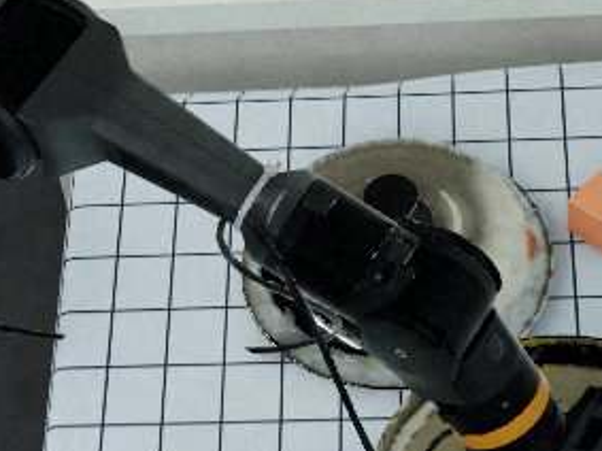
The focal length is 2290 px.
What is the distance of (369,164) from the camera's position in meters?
1.56

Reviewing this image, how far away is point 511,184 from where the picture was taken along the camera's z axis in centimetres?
155.4

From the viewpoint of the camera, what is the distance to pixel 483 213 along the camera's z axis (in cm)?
152.2

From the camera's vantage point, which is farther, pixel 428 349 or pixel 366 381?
pixel 366 381

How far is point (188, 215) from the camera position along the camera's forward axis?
159.3cm

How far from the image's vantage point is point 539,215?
1562 millimetres

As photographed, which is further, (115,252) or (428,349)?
(115,252)

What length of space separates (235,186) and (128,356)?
34.7 cm

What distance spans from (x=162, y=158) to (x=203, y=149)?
0.02 meters

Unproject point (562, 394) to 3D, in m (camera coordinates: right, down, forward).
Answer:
(0.156, 0.101, 1.378)

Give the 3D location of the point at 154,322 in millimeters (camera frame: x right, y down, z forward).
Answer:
(-99, 65, 1537)

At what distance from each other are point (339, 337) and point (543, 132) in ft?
0.78

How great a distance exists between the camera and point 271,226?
1.19 m

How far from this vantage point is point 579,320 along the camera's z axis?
1.51m

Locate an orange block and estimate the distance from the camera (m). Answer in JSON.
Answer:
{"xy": [600, 224], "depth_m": 1.520}

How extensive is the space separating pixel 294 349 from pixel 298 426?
56mm

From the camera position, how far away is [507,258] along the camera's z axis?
1503 millimetres
